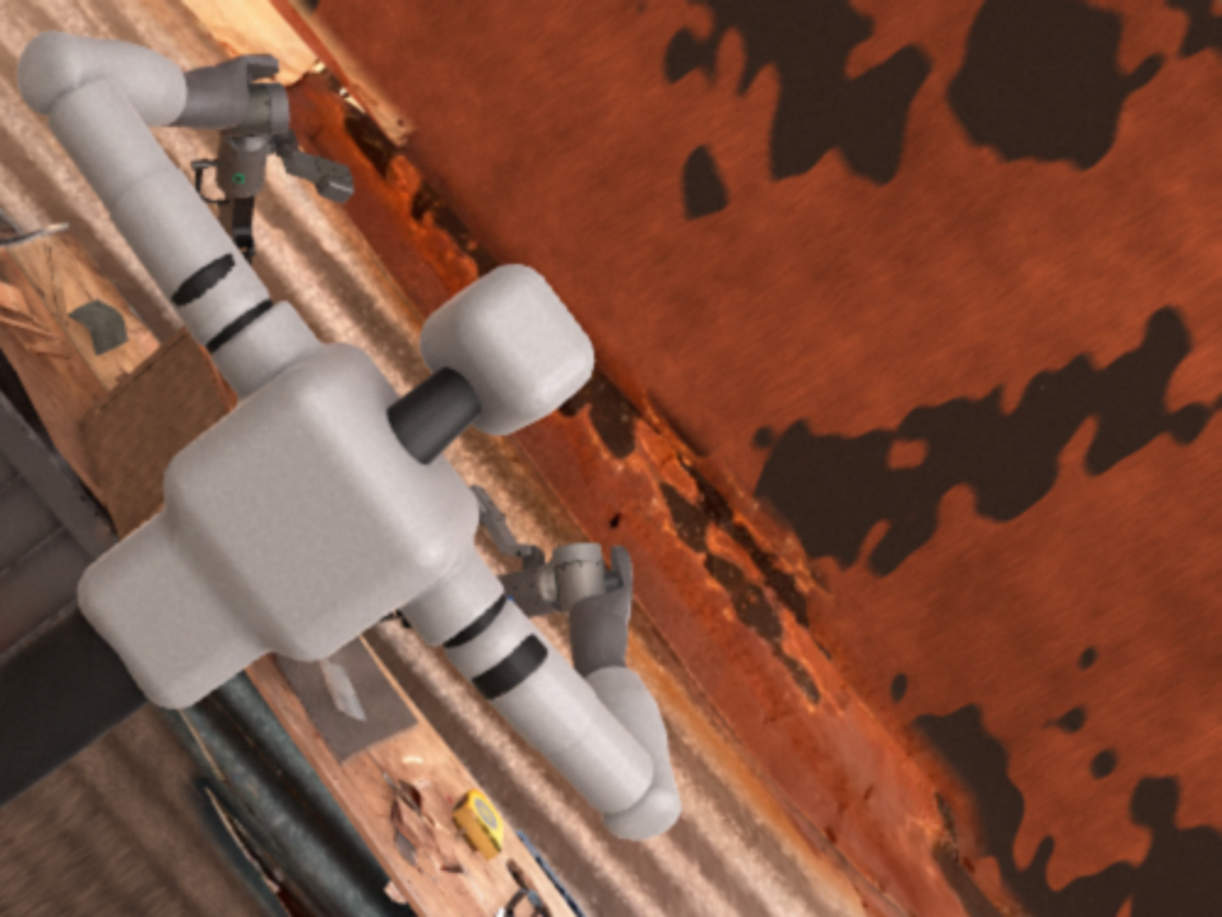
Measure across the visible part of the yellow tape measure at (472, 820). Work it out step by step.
Physical size ≈ 8.8 cm
Endpoints: (457, 797), (496, 855)
Size in the image = √((496 - 457)² + (855 - 797)²) = 70 px
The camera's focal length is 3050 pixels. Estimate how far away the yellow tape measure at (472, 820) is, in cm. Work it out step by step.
Distance from the camera = focal length × physical size / size in the image = 3050 × 8.8 / 70 = 383.4 cm
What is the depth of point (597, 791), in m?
3.275
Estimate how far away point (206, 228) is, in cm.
311.2
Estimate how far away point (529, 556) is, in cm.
359.2
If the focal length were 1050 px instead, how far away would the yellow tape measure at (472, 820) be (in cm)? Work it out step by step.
Distance from the camera = focal length × physical size / size in the image = 1050 × 8.8 / 70 = 132.0 cm
